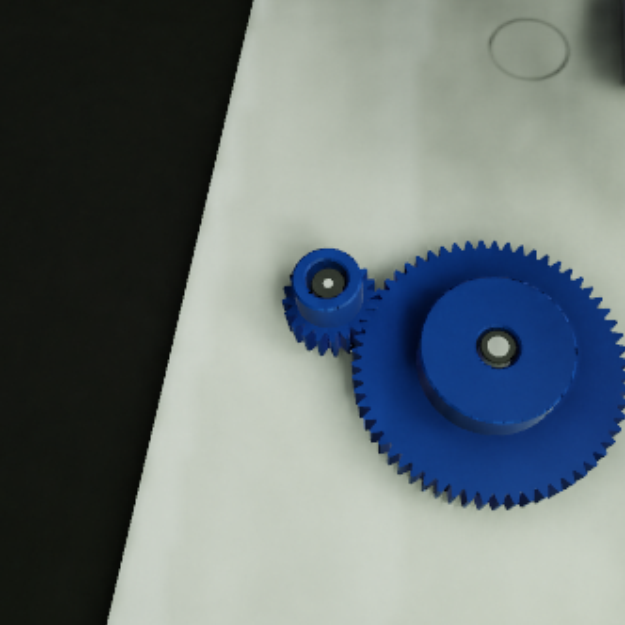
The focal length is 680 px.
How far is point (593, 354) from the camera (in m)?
0.15
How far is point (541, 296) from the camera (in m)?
0.15
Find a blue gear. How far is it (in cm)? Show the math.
Position in the image: (313, 330)
Endpoints: (290, 281), (364, 321)
Span in the image = √((364 − 290)² + (321 − 281)²) = 84 px
Real span ≈ 2.0 cm
Depth = focal length × real span ÷ span in the image = 680 × 2.0 ÷ 84 = 16.2 cm
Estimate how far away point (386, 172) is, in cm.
18.4
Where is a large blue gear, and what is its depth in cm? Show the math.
Position in the image: (447, 445)
Endpoints: (491, 246), (491, 508)
Span in the image = 508 − 246 = 262 px
Real span ≈ 6.0 cm
Depth = focal length × real span ÷ span in the image = 680 × 6.0 ÷ 262 = 15.6 cm
